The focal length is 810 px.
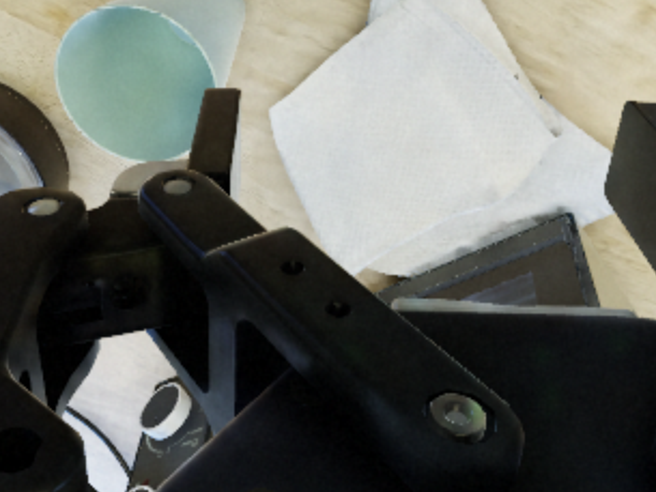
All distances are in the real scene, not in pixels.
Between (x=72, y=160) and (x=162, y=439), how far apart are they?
0.726 feet

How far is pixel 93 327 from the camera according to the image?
4.64 inches

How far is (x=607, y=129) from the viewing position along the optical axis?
0.520 metres

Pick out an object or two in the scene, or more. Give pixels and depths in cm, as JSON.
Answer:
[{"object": "teal plastic cup", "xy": [138, 67], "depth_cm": 47.8}]

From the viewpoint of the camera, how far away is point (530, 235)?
1.756 ft

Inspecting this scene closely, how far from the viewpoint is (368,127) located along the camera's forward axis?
20.36 inches

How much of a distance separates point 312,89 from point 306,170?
59mm

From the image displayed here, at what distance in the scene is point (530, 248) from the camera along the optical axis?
1.733 ft

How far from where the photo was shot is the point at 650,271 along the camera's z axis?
0.574 meters

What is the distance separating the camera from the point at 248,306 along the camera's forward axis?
94mm

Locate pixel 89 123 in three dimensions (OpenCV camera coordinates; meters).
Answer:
(-0.131, -0.067, 0.430)

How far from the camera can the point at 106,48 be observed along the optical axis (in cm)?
45.0

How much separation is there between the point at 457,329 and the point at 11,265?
54 mm

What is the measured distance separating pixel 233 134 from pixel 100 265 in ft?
0.121

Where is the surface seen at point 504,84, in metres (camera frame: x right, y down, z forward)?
(0.104, -0.097, 0.487)
